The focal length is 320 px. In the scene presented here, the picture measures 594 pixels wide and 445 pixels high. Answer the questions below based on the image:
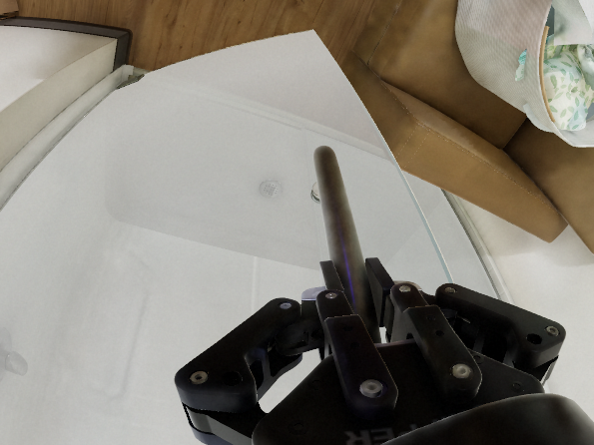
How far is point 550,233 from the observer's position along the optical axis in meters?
0.74

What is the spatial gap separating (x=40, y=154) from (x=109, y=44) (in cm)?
46.0

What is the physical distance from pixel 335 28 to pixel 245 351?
3.886 ft

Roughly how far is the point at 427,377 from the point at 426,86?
0.78 meters

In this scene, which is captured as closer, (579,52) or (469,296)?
(469,296)

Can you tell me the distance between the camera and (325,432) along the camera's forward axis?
62 mm

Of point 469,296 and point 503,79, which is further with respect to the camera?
point 503,79

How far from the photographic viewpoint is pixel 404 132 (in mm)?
547

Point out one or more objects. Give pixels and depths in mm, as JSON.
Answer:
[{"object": "brown slatted panel", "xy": [13, 7], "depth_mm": 694}]

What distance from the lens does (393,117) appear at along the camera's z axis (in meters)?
0.59

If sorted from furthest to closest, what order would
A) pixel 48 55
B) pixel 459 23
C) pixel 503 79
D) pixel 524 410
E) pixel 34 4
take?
pixel 34 4 → pixel 48 55 → pixel 459 23 → pixel 503 79 → pixel 524 410

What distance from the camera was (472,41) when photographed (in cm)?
49.1

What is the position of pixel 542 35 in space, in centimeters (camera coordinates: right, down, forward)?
(34.6, -26.0, 29.1)

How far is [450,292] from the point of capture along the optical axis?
0.382ft

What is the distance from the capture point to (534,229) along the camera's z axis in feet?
2.37

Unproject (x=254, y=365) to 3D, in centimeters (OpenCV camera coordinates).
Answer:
(-1.5, 5.0, 10.1)

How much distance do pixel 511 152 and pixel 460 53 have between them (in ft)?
1.28

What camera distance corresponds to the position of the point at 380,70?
0.70m
